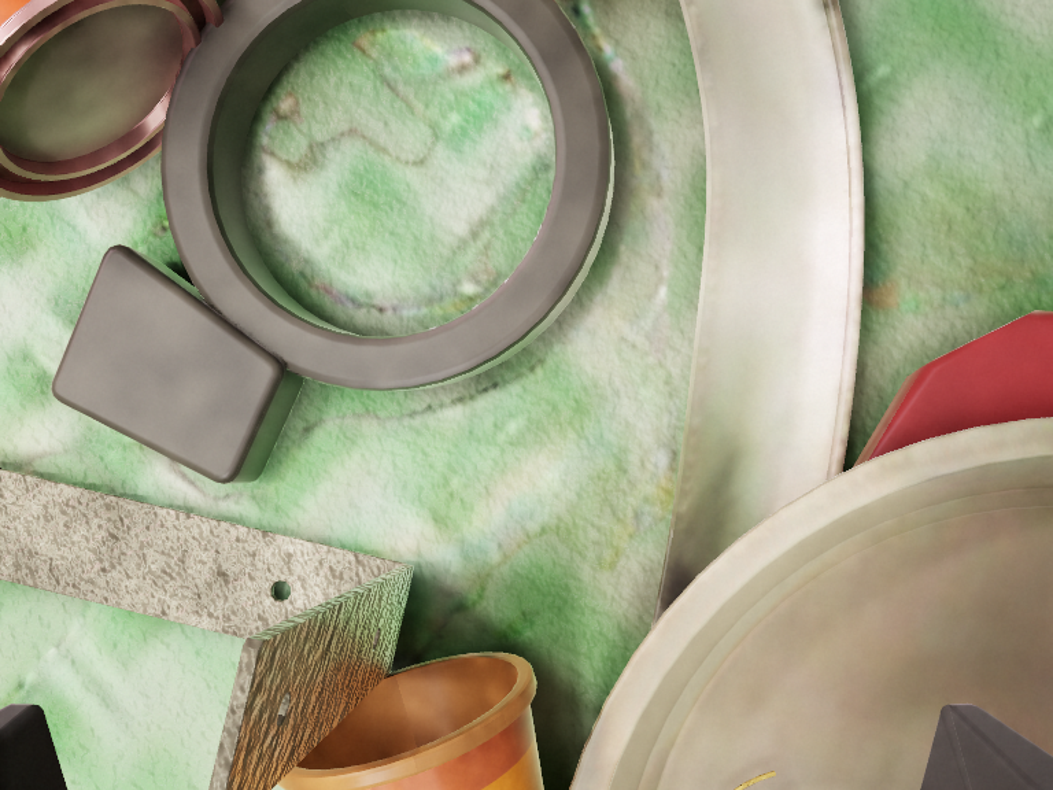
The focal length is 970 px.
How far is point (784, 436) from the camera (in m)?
0.235
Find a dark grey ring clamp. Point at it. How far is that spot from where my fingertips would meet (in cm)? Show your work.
Where the fingertips would meet: at (493, 748), depth ≈ 9.7 cm
Dark grey ring clamp: at (189, 395), depth ≈ 23.2 cm
Forward = object depth - fingertip depth = 23.2 - 9.7 = 13.5 cm
Right of the fingertips ≈ -7.7 cm
Down from the fingertips ≈ -3.5 cm
Distance = sqrt(forward^2 + right^2 + down^2) = sqrt(13.5^2 + (-7.7)^2 + (-3.5)^2) = 15.9 cm
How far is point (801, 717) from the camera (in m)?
0.215
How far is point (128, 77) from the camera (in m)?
0.233
